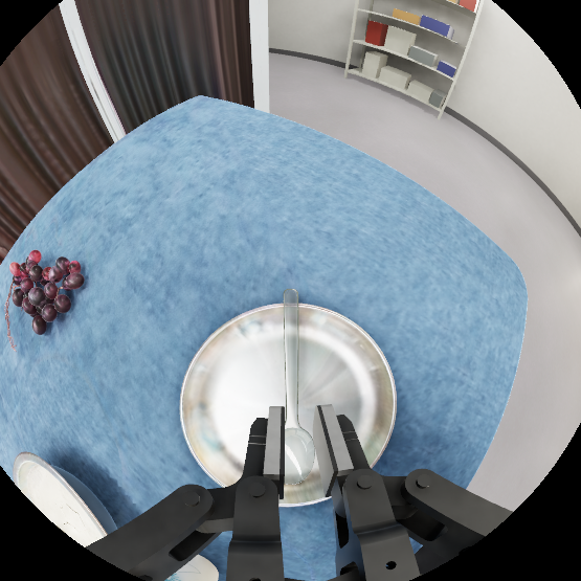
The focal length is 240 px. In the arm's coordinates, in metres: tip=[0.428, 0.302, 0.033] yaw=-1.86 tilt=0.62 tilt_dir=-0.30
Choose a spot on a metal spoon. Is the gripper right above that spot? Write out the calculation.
Metal spoon: at (303, 459)
Where the gripper would land: (293, 414)
Error right in the picture ≈ 0.007 m
Error up in the picture ≈ -0.034 m
Picture right, in the arm's axes = (cos(yaw), sin(yaw)) = (cos(-1.86), sin(-1.86)) = (-0.285, -0.958)
Picture up, in the arm's axes = (-sin(yaw), cos(yaw)) = (0.958, -0.285)
Move = error right · picture right + error up · picture up = 0.007 · (-0.285, -0.958) + (-0.034) · (0.958, -0.285) = (-0.035, 0.003) m
Target = tip + move = (0.428, 0.302) + (-0.035, 0.003) = (0.393, 0.305) m
Distance to move = √((-0.035)² + 0.003²) = 0.035 m
Lined up (within 0.02 m)? 0.035 ≥ 0.02, so no
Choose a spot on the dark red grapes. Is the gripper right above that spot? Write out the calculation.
Dark red grapes: at (40, 298)
Where the gripper would land: (293, 414)
Error right in the picture ≈ -0.226 m
Error up in the picture ≈ 0.059 m
Picture right, in the arm's axes = (cos(yaw), sin(yaw)) = (cos(-1.86), sin(-1.86)) = (-0.285, -0.958)
Picture up, in the arm's axes = (-sin(yaw), cos(yaw)) = (0.958, -0.285)
Move = error right · picture right + error up · picture up = -0.226 · (-0.285, -0.958) + 0.059 · (0.958, -0.285) = (0.121, 0.200) m
Target = tip + move = (0.428, 0.302) + (0.121, 0.200) = (0.549, 0.502) m
Distance to move = √(0.121² + 0.200²) = 0.234 m
Lined up (within 0.02 m)? 0.234 ≥ 0.02, so no
